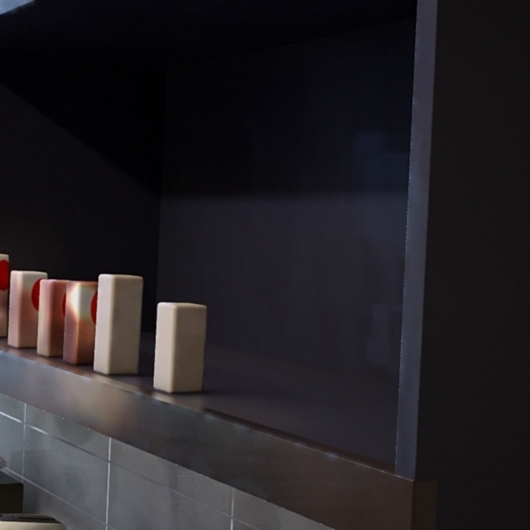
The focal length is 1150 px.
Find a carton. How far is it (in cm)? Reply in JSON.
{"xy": [118, 310], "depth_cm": 112.5}
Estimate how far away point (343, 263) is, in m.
1.29
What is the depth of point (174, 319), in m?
1.01
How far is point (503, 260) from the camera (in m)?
0.70
